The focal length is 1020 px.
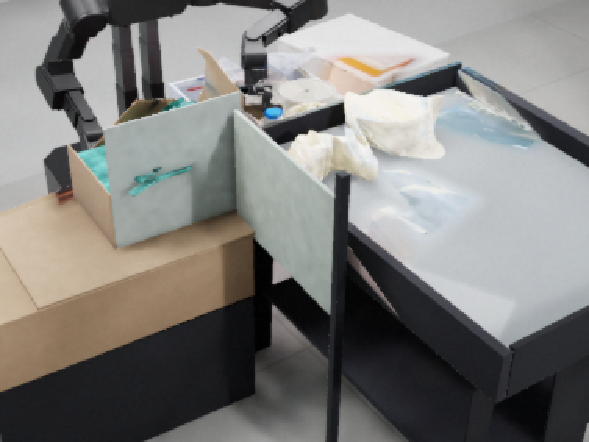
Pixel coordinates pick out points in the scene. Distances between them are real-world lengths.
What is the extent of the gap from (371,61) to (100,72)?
1353mm

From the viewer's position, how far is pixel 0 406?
8.473 ft

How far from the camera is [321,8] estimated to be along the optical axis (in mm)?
3112

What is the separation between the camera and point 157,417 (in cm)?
291.4

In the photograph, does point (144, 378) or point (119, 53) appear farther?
point (119, 53)

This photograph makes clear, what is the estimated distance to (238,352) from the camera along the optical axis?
116.44 inches

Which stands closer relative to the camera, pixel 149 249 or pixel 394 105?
pixel 149 249

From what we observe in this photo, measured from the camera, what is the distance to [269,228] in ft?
8.75

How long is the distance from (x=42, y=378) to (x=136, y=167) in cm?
58.9

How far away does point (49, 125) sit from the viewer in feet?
14.42

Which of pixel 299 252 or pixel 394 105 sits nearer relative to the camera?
pixel 299 252

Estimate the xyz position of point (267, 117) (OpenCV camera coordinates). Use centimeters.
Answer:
(-7.7, -29.7, 293.4)

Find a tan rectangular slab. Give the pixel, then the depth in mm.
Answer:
(50,235), 2732 mm

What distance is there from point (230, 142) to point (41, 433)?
91.5cm

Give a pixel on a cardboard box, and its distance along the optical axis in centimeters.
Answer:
(144, 121), 252.5 centimeters

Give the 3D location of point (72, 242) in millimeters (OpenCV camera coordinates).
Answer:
(-588, 58, 2704)

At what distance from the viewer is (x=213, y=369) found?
115.64 inches

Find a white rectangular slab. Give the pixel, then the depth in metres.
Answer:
[353, 33], 4.500 metres

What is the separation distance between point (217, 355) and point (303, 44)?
1.90 metres

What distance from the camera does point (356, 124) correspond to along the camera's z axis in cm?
281.0
